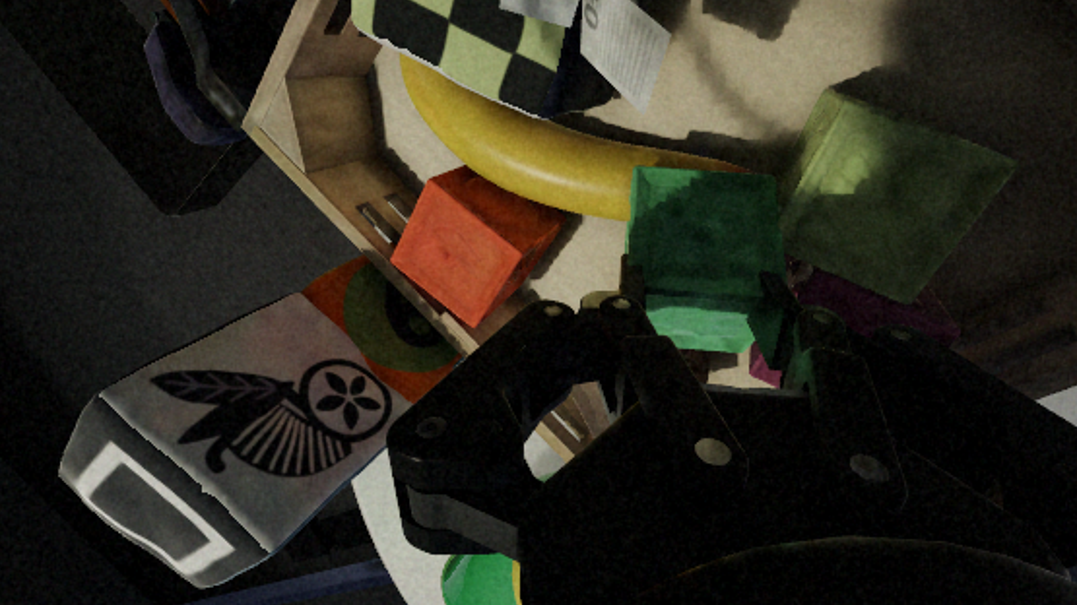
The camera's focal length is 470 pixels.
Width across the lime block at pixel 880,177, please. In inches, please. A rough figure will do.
That'd be about 3 in.

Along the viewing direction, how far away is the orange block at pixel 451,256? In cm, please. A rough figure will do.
About 22 cm.

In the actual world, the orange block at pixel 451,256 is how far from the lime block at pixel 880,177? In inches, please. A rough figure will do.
They're about 7 in apart.

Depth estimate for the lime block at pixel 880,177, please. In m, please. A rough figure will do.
0.15 m.

